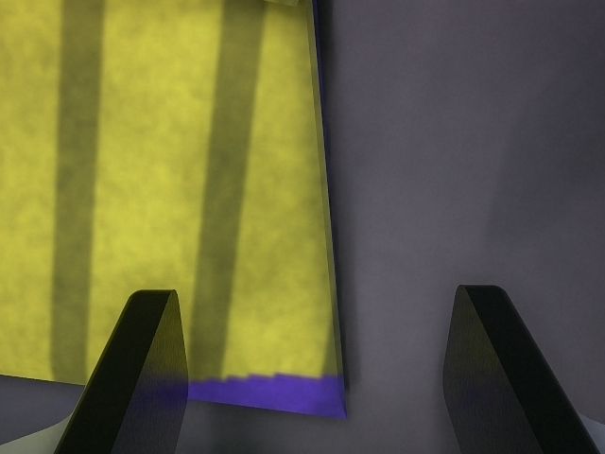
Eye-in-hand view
What's the z-distance of the spot at pixel 579,4 from the camera? I need it in mm. Tell me briefly.
Answer:
Roughly 96 millimeters.
Depth of the spot at pixel 17,436 from the viewer? I need it in mm. Answer in a sentence.
Answer:
It's roughly 116 millimeters from the lens.
Estimate the camera's range to the spot at pixel 236,430. I need it in mm. Tell me briefly.
Answer:
About 116 millimeters.
the depth at the spot at pixel 60,404? I need it in mm. Answer in a sentence.
Answer:
The camera is 114 millimeters from the spot at pixel 60,404.
Depth of the spot at pixel 92,39 from the viewer? I need it in mm. Tell me briefly.
Answer:
Estimated at 88 millimeters.
Compute the depth of the spot at pixel 423,367 in camera coordinates. I need it in mm. Answer in a sentence.
Answer:
Its depth is about 112 millimeters.
Estimate depth: the spot at pixel 424,43. I need it in mm. Answer in a sentence.
Answer:
The spot at pixel 424,43 sits about 97 millimeters away.
